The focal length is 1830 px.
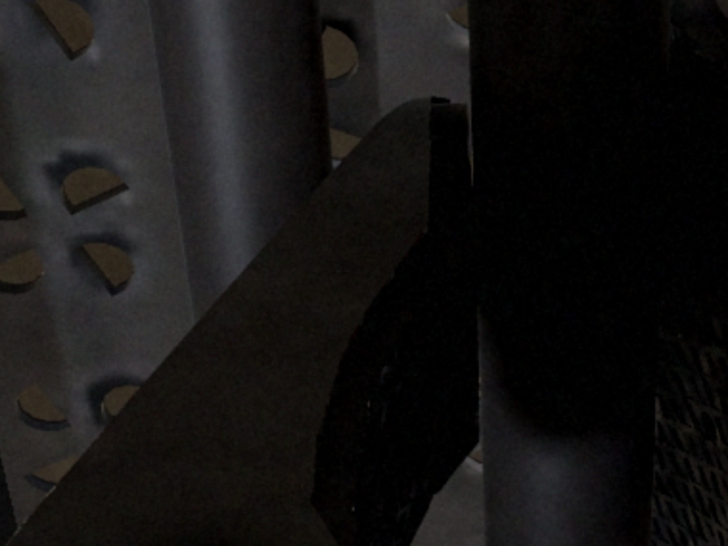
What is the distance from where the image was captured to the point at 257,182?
0.496 feet

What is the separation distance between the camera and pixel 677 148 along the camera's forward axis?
103 mm

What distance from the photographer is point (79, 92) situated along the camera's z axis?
0.162 m

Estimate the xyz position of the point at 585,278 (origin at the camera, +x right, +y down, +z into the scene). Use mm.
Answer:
(15, 0, 126)

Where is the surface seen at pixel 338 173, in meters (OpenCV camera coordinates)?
(-0.002, -0.006, 0.116)

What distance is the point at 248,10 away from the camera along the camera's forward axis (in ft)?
0.466

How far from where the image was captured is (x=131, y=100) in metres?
0.163

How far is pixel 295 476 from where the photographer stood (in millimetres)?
102

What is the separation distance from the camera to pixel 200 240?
157mm

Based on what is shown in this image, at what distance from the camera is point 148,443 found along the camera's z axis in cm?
10.5

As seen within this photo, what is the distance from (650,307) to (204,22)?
0.041m

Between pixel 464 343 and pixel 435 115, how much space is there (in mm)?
15

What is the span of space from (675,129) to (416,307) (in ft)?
0.063

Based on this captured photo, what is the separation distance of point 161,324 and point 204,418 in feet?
0.240

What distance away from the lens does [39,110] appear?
16.3 cm

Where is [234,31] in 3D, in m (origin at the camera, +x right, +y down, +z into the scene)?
(-0.010, -0.019, 0.143)

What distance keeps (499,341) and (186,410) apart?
0.111ft
